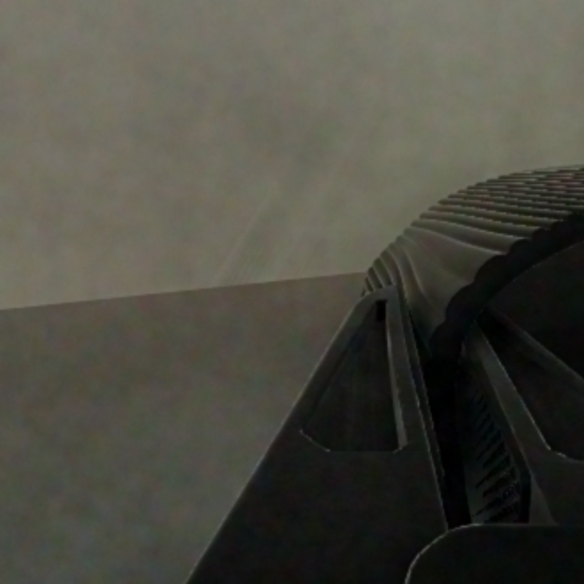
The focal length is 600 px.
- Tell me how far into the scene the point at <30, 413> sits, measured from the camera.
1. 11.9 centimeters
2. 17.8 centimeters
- 2.
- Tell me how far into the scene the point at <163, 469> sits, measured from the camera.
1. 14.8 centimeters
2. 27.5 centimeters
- 1.
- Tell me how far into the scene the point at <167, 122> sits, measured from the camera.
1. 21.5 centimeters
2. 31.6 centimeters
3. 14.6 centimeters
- 1.
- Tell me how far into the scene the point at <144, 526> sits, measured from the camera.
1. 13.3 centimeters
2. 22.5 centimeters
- 1.
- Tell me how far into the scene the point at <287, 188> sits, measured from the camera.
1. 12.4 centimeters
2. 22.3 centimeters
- 2.
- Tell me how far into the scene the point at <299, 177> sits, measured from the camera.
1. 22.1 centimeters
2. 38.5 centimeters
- 1.
